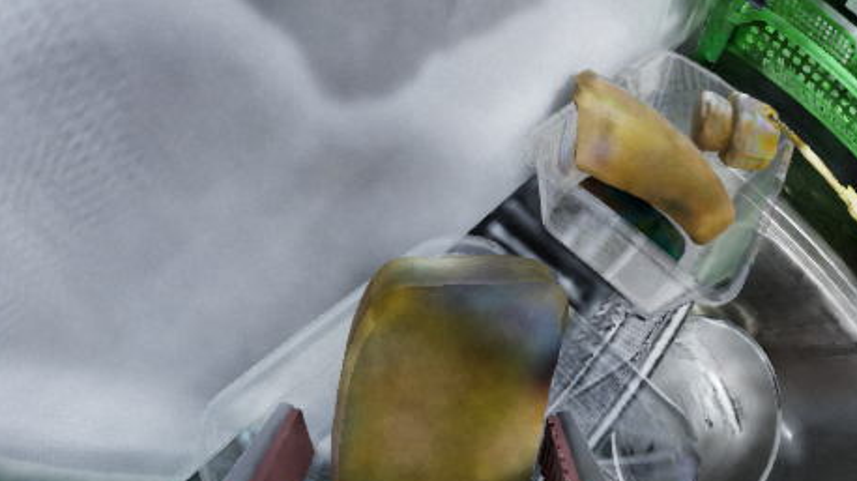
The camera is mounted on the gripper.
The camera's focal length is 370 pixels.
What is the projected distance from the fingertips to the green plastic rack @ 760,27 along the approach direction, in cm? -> roughly 19.1 centimetres
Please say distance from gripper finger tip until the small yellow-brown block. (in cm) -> roughly 20.6 centimetres
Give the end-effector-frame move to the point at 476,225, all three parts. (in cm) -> 2.0 centimetres to the right, 3.3 centimetres up and 11.3 centimetres forward
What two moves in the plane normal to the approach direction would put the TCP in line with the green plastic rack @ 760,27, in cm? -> 30.0 centimetres to the right and 21.4 centimetres up
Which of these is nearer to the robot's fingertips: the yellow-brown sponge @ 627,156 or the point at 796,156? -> the yellow-brown sponge @ 627,156
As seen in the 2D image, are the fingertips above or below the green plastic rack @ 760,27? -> below
